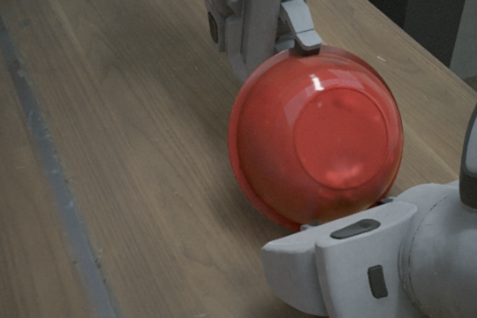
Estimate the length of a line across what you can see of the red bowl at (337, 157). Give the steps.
Physical span ~ 15.0 cm
Opposite edges: (230, 161), (397, 106)
Span in the image = sqrt((397 - 230)**2 + (161 - 106)**2) = 176 px
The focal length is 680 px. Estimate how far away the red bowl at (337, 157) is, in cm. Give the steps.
Distance from the camera = focal length * physical span / span in the image = 680 * 15.0 / 176 = 58.0 cm
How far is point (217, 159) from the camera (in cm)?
67.5
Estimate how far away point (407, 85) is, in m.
0.781
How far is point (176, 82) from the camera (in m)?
0.774
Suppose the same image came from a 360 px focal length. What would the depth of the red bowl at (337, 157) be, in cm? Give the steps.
Distance from the camera = focal length * physical span / span in the image = 360 * 15.0 / 176 = 30.7 cm
